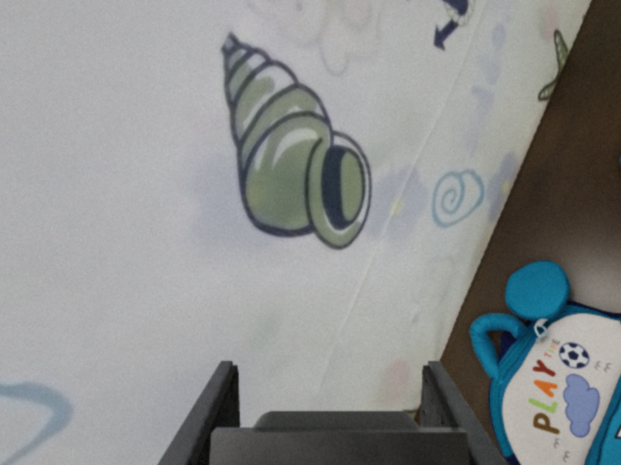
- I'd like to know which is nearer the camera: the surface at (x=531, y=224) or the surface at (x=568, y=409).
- The surface at (x=568, y=409).
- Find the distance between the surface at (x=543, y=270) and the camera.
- Approx. 55.9 cm.
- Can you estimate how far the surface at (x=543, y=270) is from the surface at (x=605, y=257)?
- Approx. 8.1 cm.
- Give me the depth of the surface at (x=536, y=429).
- Approx. 48.8 cm.
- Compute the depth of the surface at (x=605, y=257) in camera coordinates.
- Approx. 53.4 cm.
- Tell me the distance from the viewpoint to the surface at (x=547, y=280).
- Approx. 54.5 cm.
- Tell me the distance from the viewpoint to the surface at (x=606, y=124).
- Approx. 58.5 cm.
